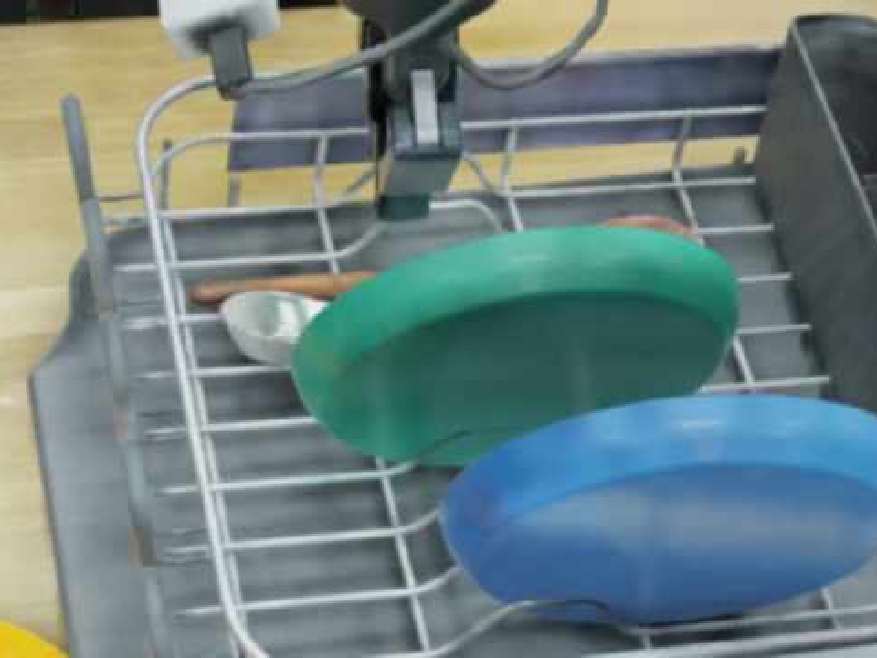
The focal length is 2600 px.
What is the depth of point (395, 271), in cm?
97.9
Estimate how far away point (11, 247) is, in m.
1.22
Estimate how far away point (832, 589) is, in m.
1.11
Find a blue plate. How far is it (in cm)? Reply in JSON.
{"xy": [728, 492], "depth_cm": 93.9}
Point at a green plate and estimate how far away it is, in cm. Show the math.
Location: (450, 351)
Edges: (305, 403), (732, 269)
Size in the image = √((732 - 305)² + (403 - 269)²) = 448 px
Real size ≈ 17.7 cm
Distance from the camera = focal length × real size / size in the image = 2600 × 17.7 / 448 = 102.7 cm
